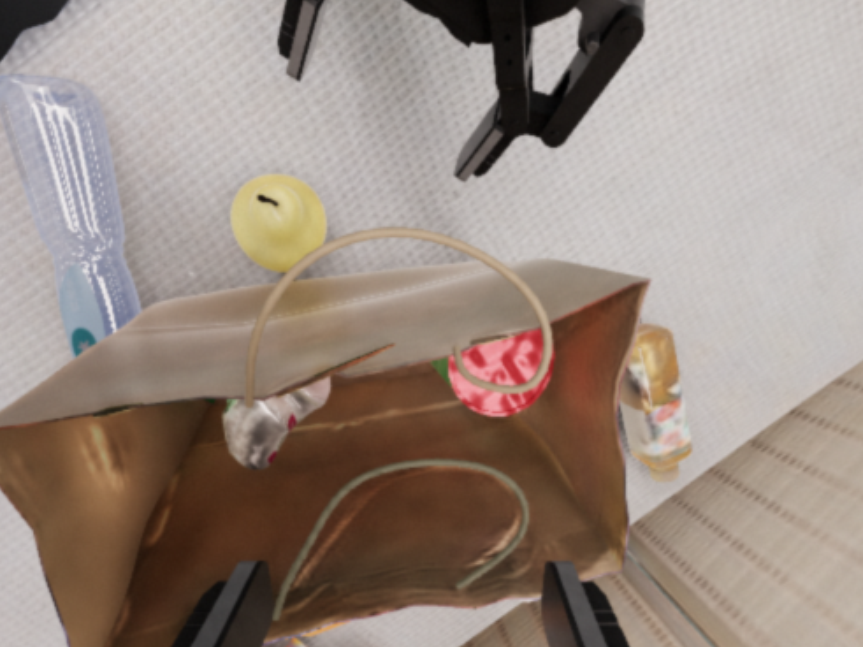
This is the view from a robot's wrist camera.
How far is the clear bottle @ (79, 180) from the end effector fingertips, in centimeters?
37.7 cm.

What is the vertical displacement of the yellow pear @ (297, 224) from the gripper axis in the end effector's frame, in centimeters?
Up by 9.5 cm.

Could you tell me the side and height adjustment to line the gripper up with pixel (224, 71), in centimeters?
Left by 16.0 cm, then up by 20.9 cm.

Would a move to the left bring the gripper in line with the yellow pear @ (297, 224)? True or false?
True.

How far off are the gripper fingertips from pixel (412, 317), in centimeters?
15.4 cm.

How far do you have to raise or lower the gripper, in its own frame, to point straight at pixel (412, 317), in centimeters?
Up by 4.8 cm.

